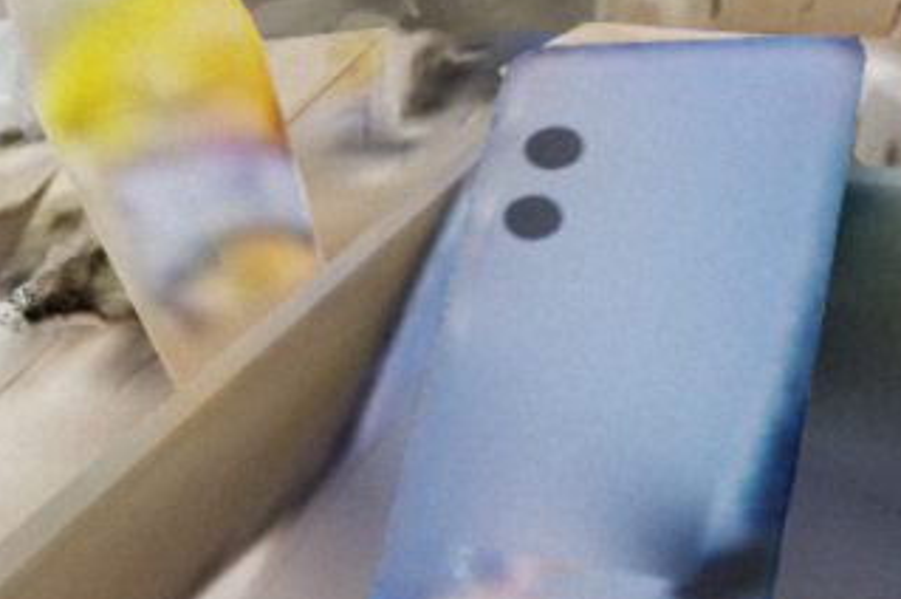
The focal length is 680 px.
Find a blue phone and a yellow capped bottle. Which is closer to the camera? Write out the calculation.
Blue phone: pixel (600, 560), depth: about 12.1 cm
Yellow capped bottle: pixel (162, 66), depth: about 15.9 cm
Depths: 12.1 < 15.9
Answer: blue phone
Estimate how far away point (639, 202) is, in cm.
14.0
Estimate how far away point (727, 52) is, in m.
0.14
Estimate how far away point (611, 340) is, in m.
0.13
